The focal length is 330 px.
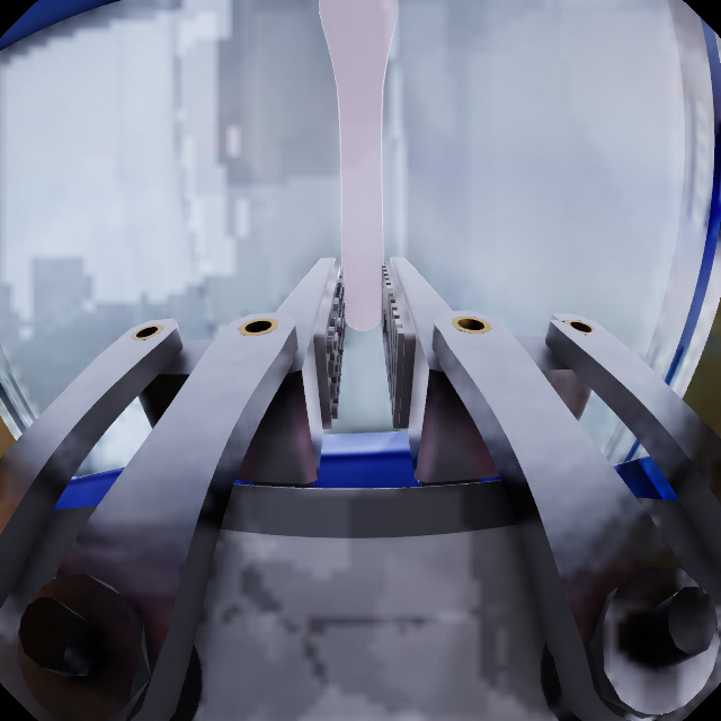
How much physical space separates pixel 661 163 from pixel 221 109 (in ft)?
0.509

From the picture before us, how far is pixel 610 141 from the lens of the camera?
0.069m

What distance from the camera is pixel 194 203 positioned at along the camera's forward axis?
0.355ft

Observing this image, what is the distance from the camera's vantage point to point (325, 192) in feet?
0.358

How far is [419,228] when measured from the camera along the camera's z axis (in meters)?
0.114

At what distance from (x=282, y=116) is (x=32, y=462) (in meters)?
0.121

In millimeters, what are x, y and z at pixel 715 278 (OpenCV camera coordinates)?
(148, -34, 78)

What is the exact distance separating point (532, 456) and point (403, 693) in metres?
0.020

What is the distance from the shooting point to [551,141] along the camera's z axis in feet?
0.259

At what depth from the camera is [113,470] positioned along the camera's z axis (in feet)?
0.457

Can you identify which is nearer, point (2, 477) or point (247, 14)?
point (2, 477)

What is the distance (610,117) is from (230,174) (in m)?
0.134

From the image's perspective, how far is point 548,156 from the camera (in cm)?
8.2

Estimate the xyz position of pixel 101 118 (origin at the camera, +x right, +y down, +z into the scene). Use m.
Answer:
(-0.099, -0.092, 0.075)

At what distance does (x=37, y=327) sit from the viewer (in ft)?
0.321

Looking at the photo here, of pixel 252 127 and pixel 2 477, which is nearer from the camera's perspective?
pixel 2 477

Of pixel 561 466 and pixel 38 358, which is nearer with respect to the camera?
pixel 561 466
